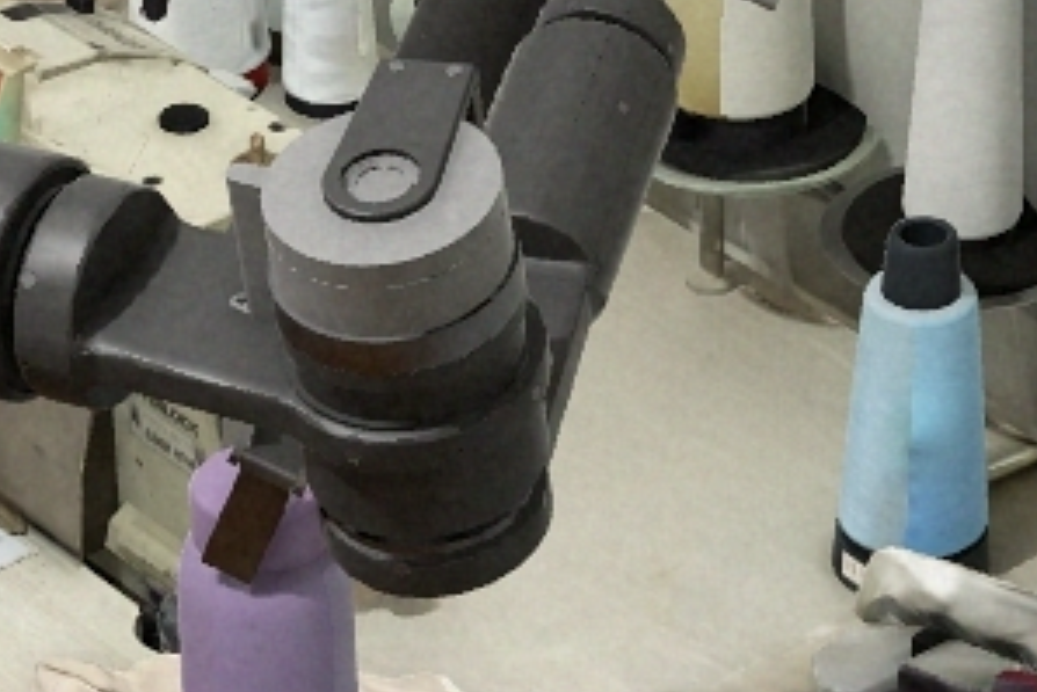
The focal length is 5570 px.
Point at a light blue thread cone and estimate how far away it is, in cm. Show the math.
Location: (892, 429)
Edges: (849, 404), (984, 398)
Apparent size = √((984 − 849)² + (404 − 398)²) = 135 px
Actual size ≈ 5.9 cm
Depth = focal length × actual size ÷ apparent size = 5570 × 5.9 ÷ 135 = 243.4 cm
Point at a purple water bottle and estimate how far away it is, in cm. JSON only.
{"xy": [241, 652], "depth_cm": 218.4}
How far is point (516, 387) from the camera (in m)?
1.704
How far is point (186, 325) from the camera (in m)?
1.744
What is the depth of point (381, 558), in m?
1.744
